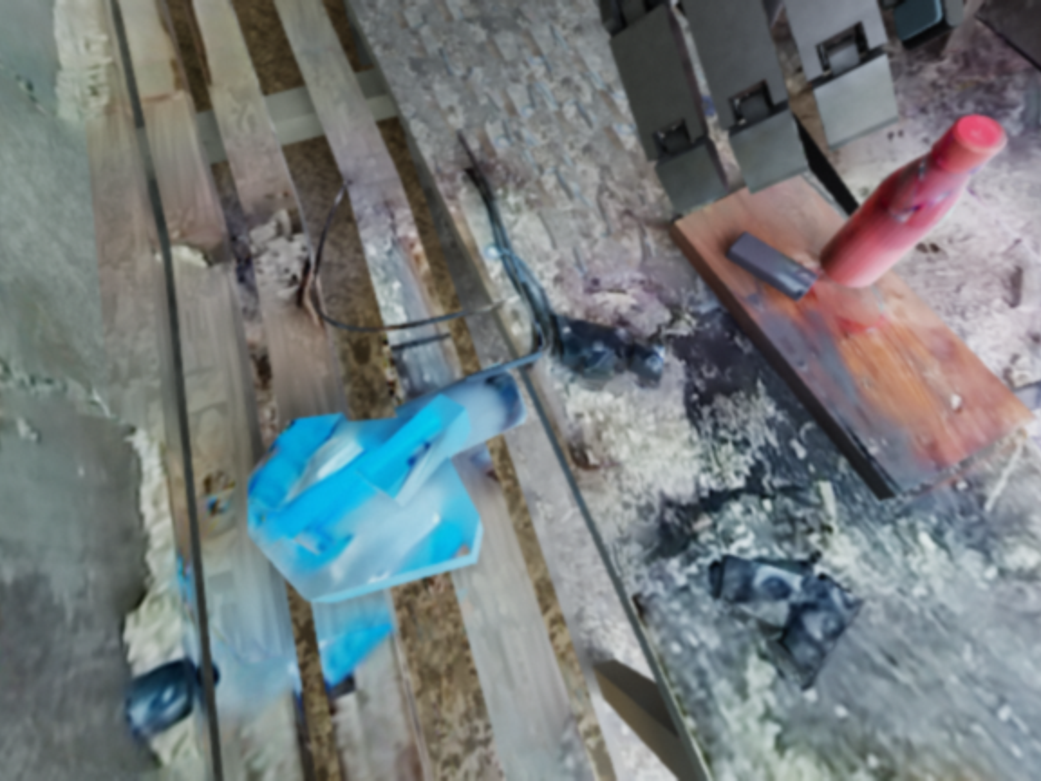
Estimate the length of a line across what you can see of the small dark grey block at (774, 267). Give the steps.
Real size ≈ 8.3 cm
Opposite edges: (734, 242), (808, 289)
Size in pixels = √((808 - 734)² + (289 - 242)²) = 88 px
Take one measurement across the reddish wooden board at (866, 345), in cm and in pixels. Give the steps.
Real size ≈ 32.9 cm
Opposite edges: (742, 189), (959, 461)
Size in pixels = √((959 - 742)² + (461 - 189)²) = 348 px
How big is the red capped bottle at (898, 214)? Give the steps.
Real size ≈ 13.1 cm
Opposite edges: (833, 280), (944, 168)
Size in pixels = √((944 - 833)² + (280 - 168)²) = 158 px
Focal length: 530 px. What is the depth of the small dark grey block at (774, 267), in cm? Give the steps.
Distance from the camera = focal length · real size / size in pixels = 530 · 8.3 / 88 = 50.0 cm
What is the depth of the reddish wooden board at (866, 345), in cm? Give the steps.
Distance from the camera = focal length · real size / size in pixels = 530 · 32.9 / 348 = 50.1 cm
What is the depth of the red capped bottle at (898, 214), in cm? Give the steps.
Distance from the camera = focal length · real size / size in pixels = 530 · 13.1 / 158 = 43.9 cm
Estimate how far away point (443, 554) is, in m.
0.432
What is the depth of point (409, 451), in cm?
40.6
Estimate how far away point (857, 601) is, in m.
0.432
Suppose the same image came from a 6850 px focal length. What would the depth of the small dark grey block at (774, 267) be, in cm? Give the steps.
Distance from the camera = focal length · real size / size in pixels = 6850 · 8.3 / 88 = 646.1 cm
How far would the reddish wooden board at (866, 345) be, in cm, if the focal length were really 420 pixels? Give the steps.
Distance from the camera = focal length · real size / size in pixels = 420 · 32.9 / 348 = 39.7 cm
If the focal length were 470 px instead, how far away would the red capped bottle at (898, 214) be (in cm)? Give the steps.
Distance from the camera = focal length · real size / size in pixels = 470 · 13.1 / 158 = 39.0 cm
